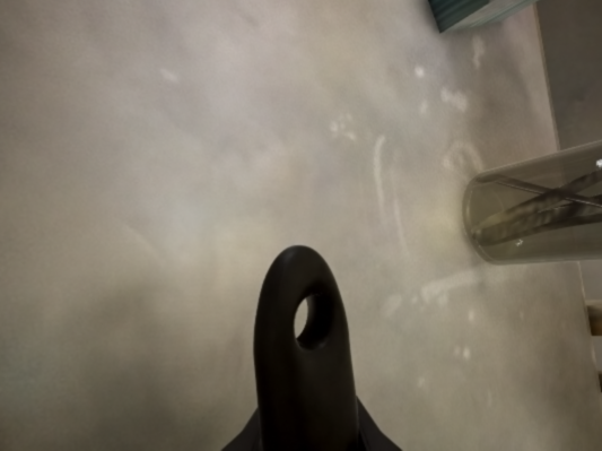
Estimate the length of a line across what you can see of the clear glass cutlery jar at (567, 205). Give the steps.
Real span ≈ 7.5 cm
Edge pixels: (564, 150), (571, 261)
Span in pixels = √((571 - 564)² + (261 - 150)²) = 111 px
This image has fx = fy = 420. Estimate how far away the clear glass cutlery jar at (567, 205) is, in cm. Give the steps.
Distance from the camera = focal length · real span / span in pixels = 420 · 7.5 / 111 = 28.4 cm
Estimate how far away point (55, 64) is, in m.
0.180
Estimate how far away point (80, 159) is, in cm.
18.1
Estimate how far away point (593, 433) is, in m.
0.403
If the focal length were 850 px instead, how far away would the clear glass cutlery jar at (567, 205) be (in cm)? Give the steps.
Distance from the camera = focal length · real span / span in pixels = 850 · 7.5 / 111 = 57.4 cm
